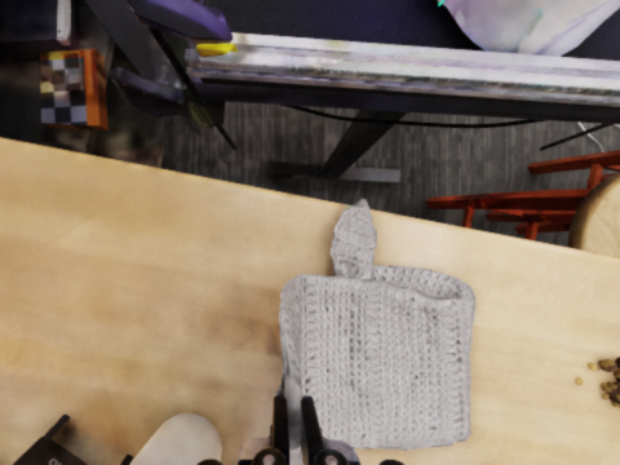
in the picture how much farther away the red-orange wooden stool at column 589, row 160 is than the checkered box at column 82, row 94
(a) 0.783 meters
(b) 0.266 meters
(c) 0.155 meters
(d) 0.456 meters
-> d
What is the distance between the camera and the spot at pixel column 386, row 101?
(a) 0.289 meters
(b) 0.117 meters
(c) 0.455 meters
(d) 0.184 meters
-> a
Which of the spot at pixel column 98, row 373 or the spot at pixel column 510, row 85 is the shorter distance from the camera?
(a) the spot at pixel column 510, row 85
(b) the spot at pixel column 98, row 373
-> b
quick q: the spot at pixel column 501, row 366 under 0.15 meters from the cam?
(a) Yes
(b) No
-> b
